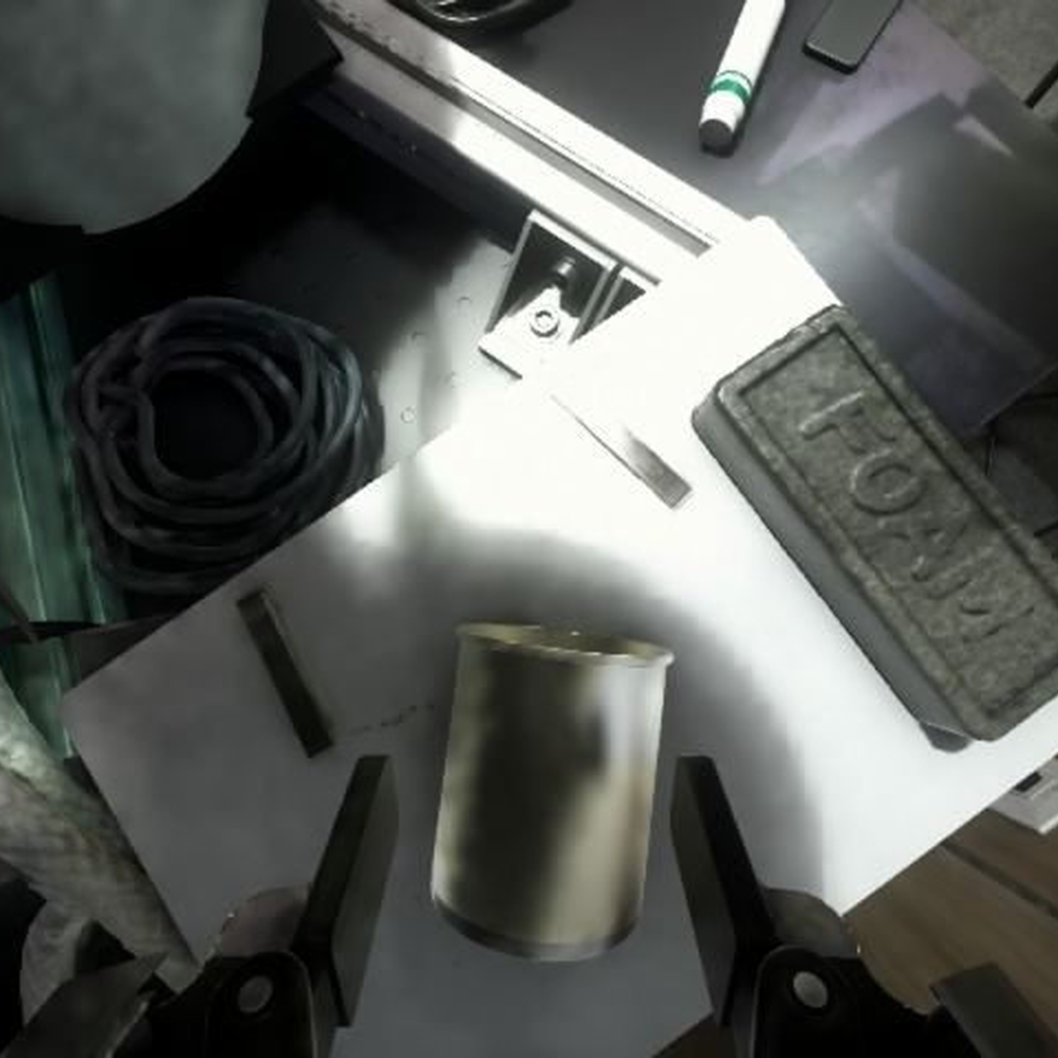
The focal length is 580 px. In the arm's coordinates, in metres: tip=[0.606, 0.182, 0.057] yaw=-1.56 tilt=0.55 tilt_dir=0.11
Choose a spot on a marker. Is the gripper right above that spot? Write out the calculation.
Marker: pixel (741, 76)
Spot straight below the gripper: (536, 759)
Offset right in the picture ≈ 0.086 m
Offset up in the picture ≈ 0.269 m
Picture right, in the arm's axes = (cos(yaw), sin(yaw)) = (cos(-1.56), sin(-1.56)) = (0.011, -1.000)
Picture up, in the arm's axes = (-sin(yaw), cos(yaw)) = (1.000, 0.011)
Move = offset right × picture right + offset up × picture up = 0.086 × (0.011, -1.000) + 0.269 × (1.000, 0.011) = (0.270, -0.083) m
New position = tip + move = (0.606, 0.182) + (0.270, -0.083) = (0.876, 0.099) m
Length of the move = √(0.270² + (-0.083)²) = 0.282 m
Lined up (within 0.02 m)? 0.282 ≥ 0.02, so no
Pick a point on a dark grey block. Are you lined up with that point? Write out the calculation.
Dark grey block: pixel (931, 613)
Spot straight below the gripper: (536, 759)
Offset right in the picture ≈ 0.109 m
Offset up in the picture ≈ 0.032 m
Picture right, in the arm's axes = (cos(yaw), sin(yaw)) = (cos(-1.56), sin(-1.56)) = (0.011, -1.000)
Picture up, in the arm's axes = (-sin(yaw), cos(yaw)) = (1.000, 0.011)
Move = offset right × picture right + offset up × picture up = 0.109 × (0.011, -1.000) + 0.032 × (1.000, 0.011) = (0.033, -0.109) m
New position = tip + move = (0.606, 0.182) + (0.033, -0.109) = (0.639, 0.073) m
Length of the move = √(0.033² + (-0.109)²) = 0.114 m
Lined up (within 0.02 m)? 0.114 ≥ 0.02, so no
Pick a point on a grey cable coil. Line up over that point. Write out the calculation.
Grey cable coil: pixel (221, 329)
Spot straight below the gripper: (536, 759)
Offset right in the picture ≈ -0.144 m
Offset up in the picture ≈ 0.156 m
Picture right, in the arm's axes = (cos(yaw), sin(yaw)) = (cos(-1.56), sin(-1.56)) = (0.011, -1.000)
Picture up, in the arm's axes = (-sin(yaw), cos(yaw)) = (1.000, 0.011)
Move = offset right × picture right + offset up × picture up = -0.144 × (0.011, -1.000) + 0.156 × (1.000, 0.011) = (0.154, 0.146) m
New position = tip + move = (0.606, 0.182) + (0.154, 0.146) = (0.760, 0.328) m
Length of the move = √(0.154² + 0.146²) = 0.212 m
Already lined up (within 0.02 m)? 0.212 ≥ 0.02, so no
